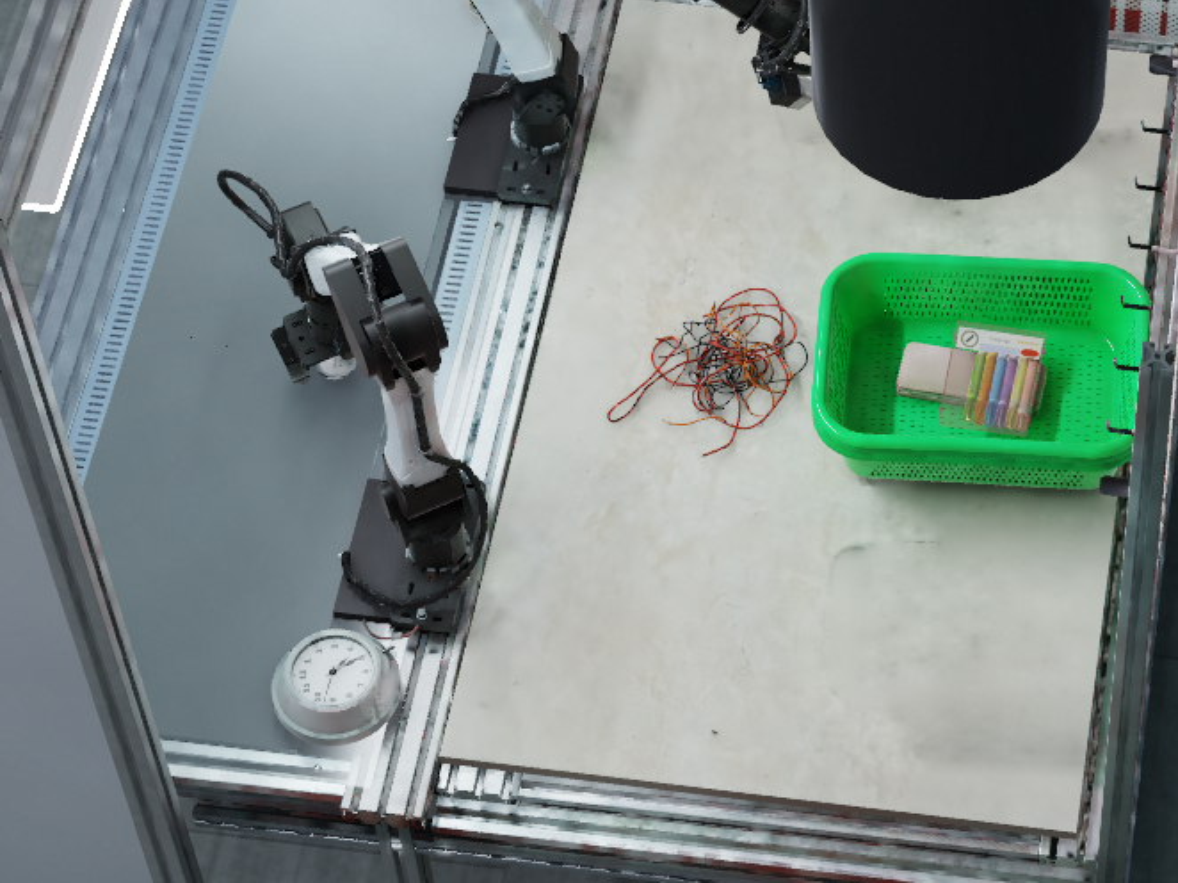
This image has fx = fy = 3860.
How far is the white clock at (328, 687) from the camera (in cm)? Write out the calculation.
Physical size ≈ 14.3 cm
Opposite edges: (270, 687), (401, 687)
Size in the image = 401 − 270 = 131 px
Depth = focal length × physical size / size in the image = 3860 × 14.3 / 131 = 421.4 cm
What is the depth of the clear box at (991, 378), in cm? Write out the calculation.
Physical size ≈ 10.5 cm
Opposite edges: (946, 370), (1037, 387)
Size in the image = √((1037 − 946)² + (387 − 370)²) = 93 px
Depth = focal length × physical size / size in the image = 3860 × 10.5 / 93 = 435.8 cm
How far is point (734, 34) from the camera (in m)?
4.789
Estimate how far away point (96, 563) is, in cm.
376.3
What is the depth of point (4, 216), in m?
3.356
